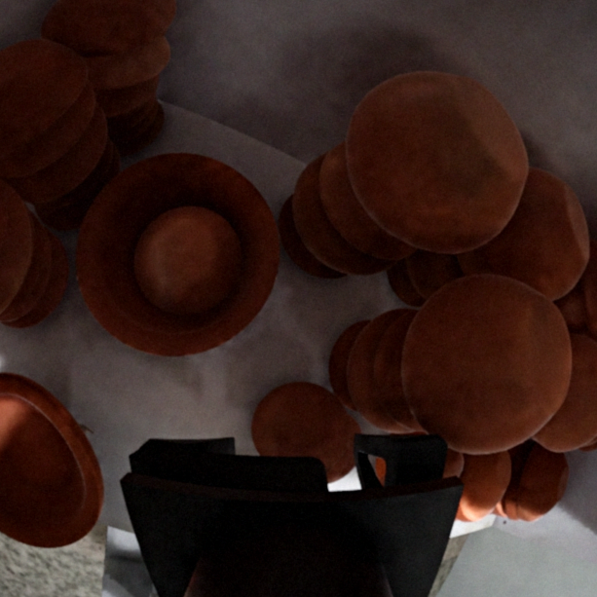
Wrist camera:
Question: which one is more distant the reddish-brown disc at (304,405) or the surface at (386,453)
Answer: The reddish-brown disc at (304,405) is more distant.

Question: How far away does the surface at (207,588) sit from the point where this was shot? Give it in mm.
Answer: Around 42 mm.

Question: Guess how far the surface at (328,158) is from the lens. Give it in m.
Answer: The surface at (328,158) sits about 0.152 m away.

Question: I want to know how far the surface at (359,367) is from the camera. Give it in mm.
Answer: I'd say 176 mm.

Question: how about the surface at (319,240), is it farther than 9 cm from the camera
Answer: yes

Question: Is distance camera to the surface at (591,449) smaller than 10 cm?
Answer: no

